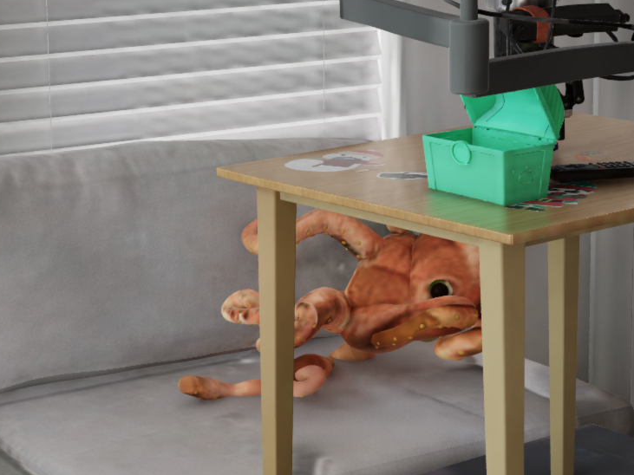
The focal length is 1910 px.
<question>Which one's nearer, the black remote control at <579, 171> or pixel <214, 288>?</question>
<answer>Between pixel <214, 288> and the black remote control at <579, 171>, the nearer to the camera turns out to be the black remote control at <579, 171>.</answer>
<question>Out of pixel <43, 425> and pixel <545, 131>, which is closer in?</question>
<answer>Comparing pixel <43, 425> and pixel <545, 131>, the smaller distance from the camera belongs to pixel <545, 131>.</answer>
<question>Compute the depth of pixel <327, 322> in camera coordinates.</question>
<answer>The camera is separated from pixel <327, 322> by 307 centimetres.</answer>
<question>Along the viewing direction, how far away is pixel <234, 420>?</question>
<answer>Looking through the camera, pixel <234, 420> is about 298 centimetres away.</answer>
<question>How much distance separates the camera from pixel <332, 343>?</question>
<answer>Pixel <332, 343> is at a depth of 338 centimetres.</answer>
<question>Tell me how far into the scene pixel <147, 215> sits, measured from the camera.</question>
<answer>In camera coordinates, pixel <147, 215> has a depth of 320 centimetres.</answer>
